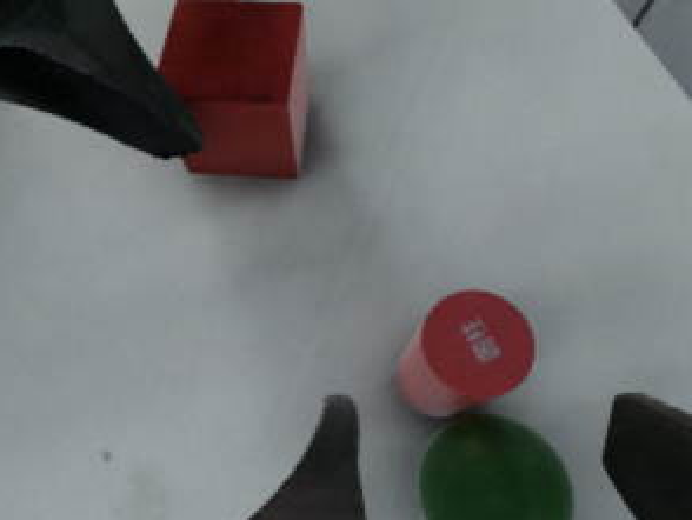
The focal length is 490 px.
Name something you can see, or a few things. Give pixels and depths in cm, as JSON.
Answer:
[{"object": "green ball", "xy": [495, 492], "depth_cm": 12.7}, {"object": "red cylinder", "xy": [476, 337], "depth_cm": 12.7}]

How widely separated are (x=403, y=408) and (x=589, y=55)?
0.629 feet

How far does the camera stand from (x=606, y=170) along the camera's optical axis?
0.221 metres

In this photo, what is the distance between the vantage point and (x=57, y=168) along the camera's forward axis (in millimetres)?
214

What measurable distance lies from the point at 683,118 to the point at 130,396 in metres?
0.265

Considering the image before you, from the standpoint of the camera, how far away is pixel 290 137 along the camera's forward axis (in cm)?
18.7

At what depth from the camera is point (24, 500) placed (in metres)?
0.160

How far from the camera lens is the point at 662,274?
202 mm

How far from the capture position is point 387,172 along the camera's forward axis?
218mm

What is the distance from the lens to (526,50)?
247 millimetres

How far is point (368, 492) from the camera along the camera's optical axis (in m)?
0.165

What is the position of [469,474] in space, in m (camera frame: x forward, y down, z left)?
(0.131, 0.059, -0.032)

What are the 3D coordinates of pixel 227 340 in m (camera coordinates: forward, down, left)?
(0.185, 0.032, 0.048)
